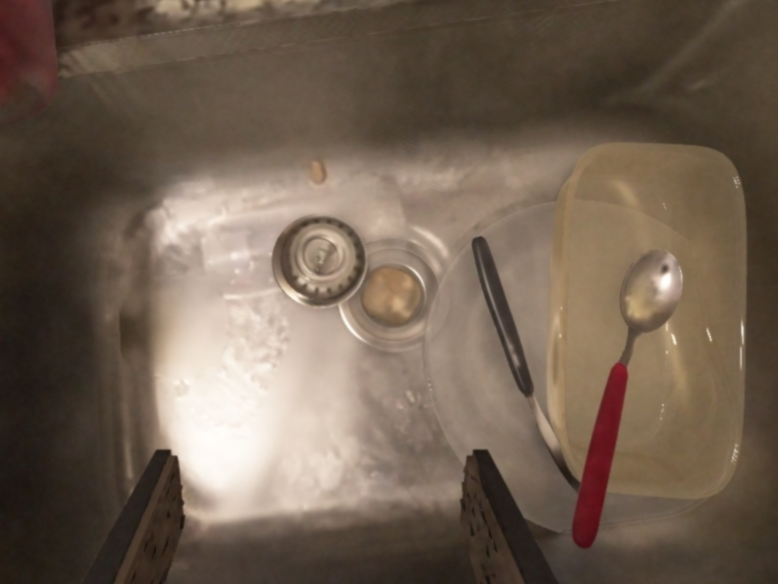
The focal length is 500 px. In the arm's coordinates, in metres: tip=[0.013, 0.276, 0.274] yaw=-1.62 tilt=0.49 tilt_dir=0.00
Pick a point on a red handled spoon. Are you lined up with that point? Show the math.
Red handled spoon: at (651, 272)
Spot straight below the gripper: (332, 399)
Gap right in the image ≈ 0.220 m
Gap up in the image ≈ 0.089 m
Image right, in the arm's axes = (cos(yaw), sin(yaw)) = (cos(-1.62), sin(-1.62)) = (-0.049, -0.999)
Image up, in the arm's axes = (-sin(yaw), cos(yaw)) = (0.999, -0.049)
Move = gap right * image right + gap up * image up = 0.220 * (-0.049, -0.999) + 0.089 * (0.999, -0.049) = (0.078, -0.224) m
New position = tip + move = (0.013, 0.276) + (0.078, -0.224) = (0.091, 0.052) m
Distance to move = sqrt(0.078^2 + (-0.224)^2) = 0.237 m
Lined up (within 0.02 m)? 0.237 >= 0.02, so no
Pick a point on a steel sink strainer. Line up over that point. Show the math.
Steel sink strainer: at (306, 272)
Spot straight below the gripper: (332, 399)
Gap right in the image ≈ -0.020 m
Gap up in the image ≈ 0.091 m
Image right, in the arm's axes = (cos(yaw), sin(yaw)) = (cos(-1.62), sin(-1.62)) = (-0.049, -0.999)
Image up, in the arm's axes = (-sin(yaw), cos(yaw)) = (0.999, -0.049)
Move = gap right * image right + gap up * image up = -0.020 * (-0.049, -0.999) + 0.091 * (0.999, -0.049) = (0.092, 0.016) m
New position = tip + move = (0.013, 0.276) + (0.092, 0.016) = (0.105, 0.292) m
Distance to move = sqrt(0.092^2 + 0.016^2) = 0.093 m
Lined up to begin with (within 0.02 m)? 0.093 >= 0.02, so no
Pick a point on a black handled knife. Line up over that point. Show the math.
Black handled knife: at (500, 305)
Spot straight below the gripper: (332, 399)
Gap right in the image ≈ 0.114 m
Gap up in the image ≈ 0.066 m
Image right, in the arm's axes = (cos(yaw), sin(yaw)) = (cos(-1.62), sin(-1.62)) = (-0.049, -0.999)
Image up, in the arm's axes = (-sin(yaw), cos(yaw)) = (0.999, -0.049)
Move = gap right * image right + gap up * image up = 0.114 * (-0.049, -0.999) + 0.066 * (0.999, -0.049) = (0.060, -0.117) m
New position = tip + move = (0.013, 0.276) + (0.060, -0.117) = (0.073, 0.159) m
Distance to move = sqrt(0.060^2 + (-0.117)^2) = 0.131 m
Lined up to begin with (within 0.02 m)? 0.131 >= 0.02, so no
